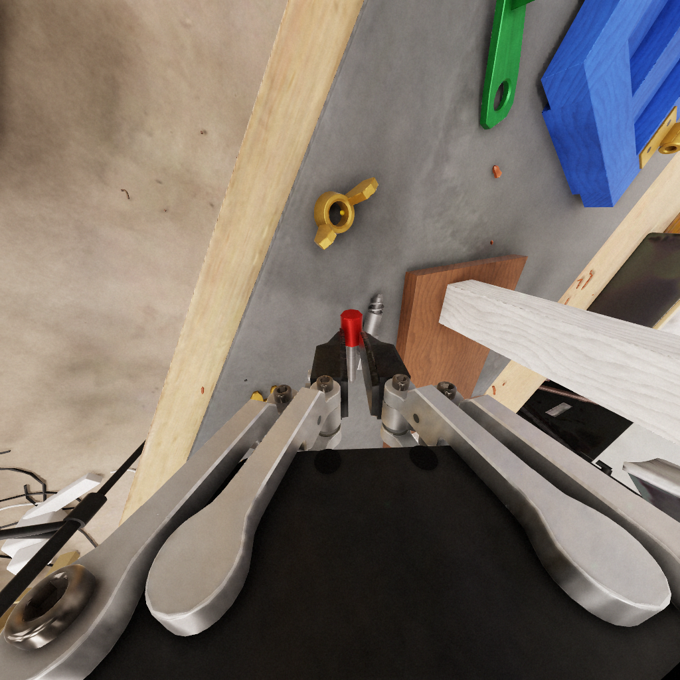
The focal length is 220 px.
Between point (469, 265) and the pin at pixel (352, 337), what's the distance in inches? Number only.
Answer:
5.4
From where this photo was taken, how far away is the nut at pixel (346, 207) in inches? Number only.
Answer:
4.9
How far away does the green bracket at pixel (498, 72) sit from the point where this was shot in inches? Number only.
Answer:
4.9
